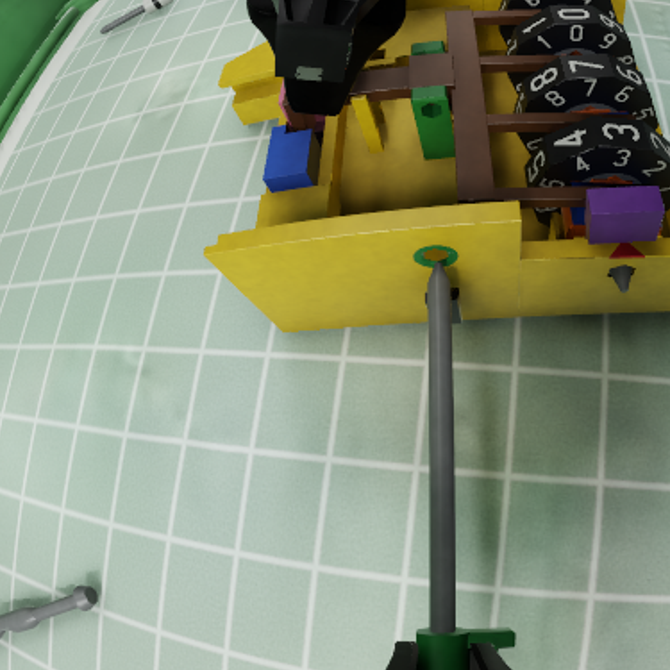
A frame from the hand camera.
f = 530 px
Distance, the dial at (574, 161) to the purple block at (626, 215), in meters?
around 0.035 m

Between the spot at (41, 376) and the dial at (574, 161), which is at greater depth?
the spot at (41, 376)

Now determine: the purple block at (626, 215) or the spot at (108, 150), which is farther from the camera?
the spot at (108, 150)

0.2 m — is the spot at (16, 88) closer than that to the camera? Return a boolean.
false

